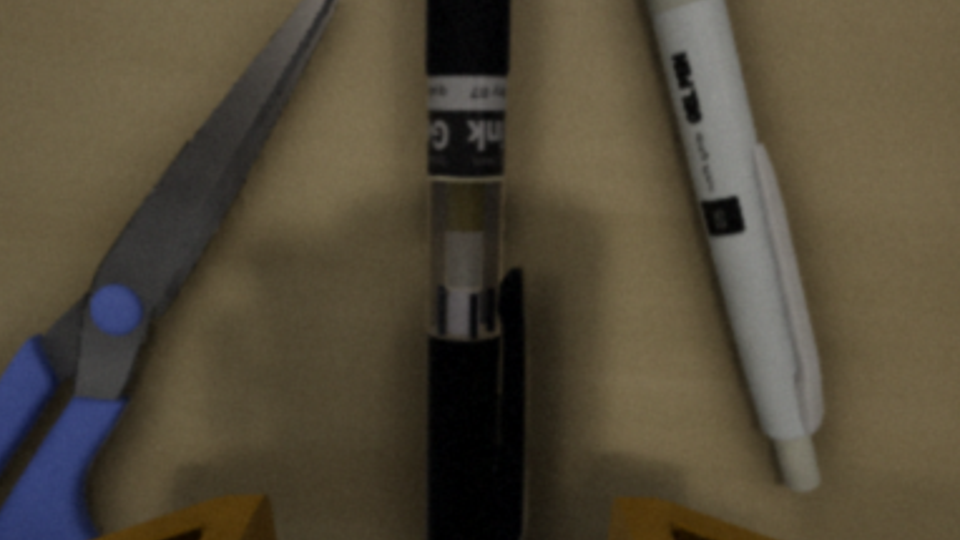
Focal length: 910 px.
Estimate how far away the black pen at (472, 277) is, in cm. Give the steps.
Physical size ≈ 1.5 cm
Endpoints: (427, 277), (525, 277)
Size in the image = 525 - 427 = 98 px
Depth = focal length * physical size / size in the image = 910 * 1.5 / 98 = 13.9 cm
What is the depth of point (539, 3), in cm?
14.2
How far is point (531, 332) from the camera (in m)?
0.152
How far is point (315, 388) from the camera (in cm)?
15.6
